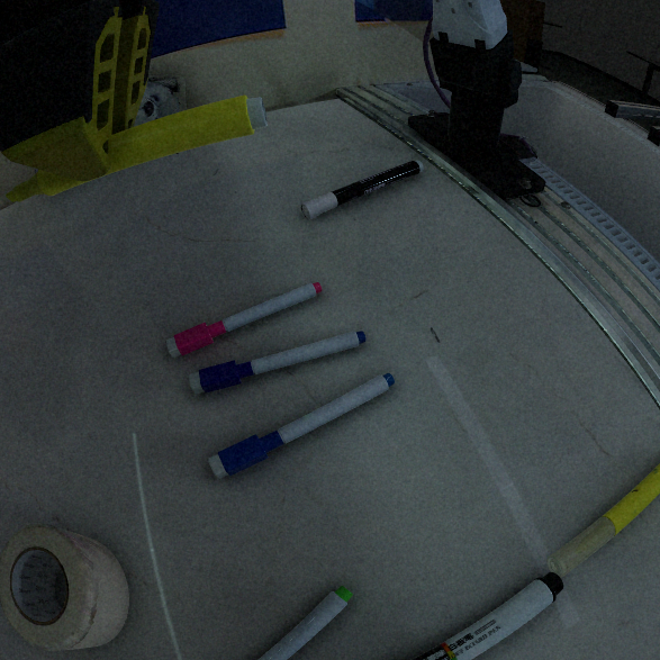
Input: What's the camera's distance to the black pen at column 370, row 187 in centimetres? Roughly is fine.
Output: 34
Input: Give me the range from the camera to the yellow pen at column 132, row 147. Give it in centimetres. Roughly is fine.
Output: 11
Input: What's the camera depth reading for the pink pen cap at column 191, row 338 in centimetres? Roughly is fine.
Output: 24
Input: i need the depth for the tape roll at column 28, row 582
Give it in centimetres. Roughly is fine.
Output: 13
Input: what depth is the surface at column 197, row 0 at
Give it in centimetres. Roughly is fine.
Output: 38
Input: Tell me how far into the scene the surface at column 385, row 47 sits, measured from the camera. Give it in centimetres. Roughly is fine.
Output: 55
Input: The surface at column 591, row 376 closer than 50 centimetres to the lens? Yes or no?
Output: yes
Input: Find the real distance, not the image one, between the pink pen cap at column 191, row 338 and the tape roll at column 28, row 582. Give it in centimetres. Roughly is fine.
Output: 19
